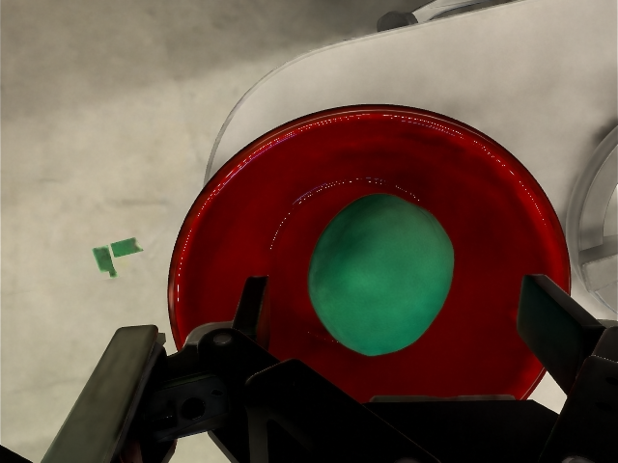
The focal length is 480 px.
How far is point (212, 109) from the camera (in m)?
0.669
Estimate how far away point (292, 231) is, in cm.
23.5
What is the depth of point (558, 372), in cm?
13.6
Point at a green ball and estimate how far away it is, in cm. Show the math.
Location: (408, 252)
Edge pixels: (343, 346), (415, 203)
Size in the image = √((415 - 343)² + (346 - 203)²) = 160 px
Real size ≈ 6.4 cm
Depth = focal length · real size / size in the image = 480 · 6.4 / 160 = 19.2 cm
